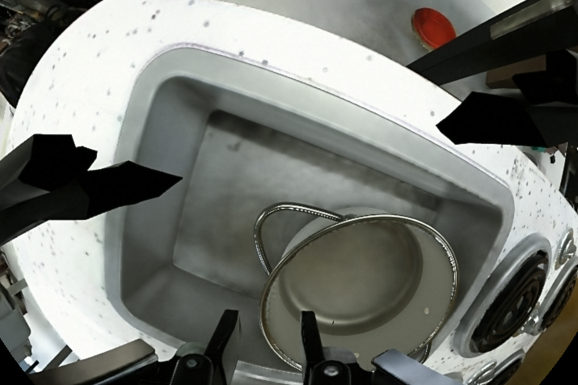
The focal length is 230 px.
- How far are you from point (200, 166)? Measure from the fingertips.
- 12.1 centimetres
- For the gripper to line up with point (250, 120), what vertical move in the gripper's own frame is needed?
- 11.2 centimetres up
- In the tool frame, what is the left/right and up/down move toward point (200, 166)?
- 5.8 centimetres left, 8.0 centimetres up
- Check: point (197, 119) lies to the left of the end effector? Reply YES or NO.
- YES
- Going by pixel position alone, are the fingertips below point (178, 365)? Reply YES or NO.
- NO
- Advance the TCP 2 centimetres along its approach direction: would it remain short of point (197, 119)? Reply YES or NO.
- YES
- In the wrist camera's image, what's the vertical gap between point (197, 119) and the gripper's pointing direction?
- 11.1 centimetres up
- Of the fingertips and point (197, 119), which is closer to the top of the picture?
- point (197, 119)
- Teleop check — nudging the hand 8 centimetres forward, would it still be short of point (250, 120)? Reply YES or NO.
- NO
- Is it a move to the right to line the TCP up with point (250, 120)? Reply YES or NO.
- NO
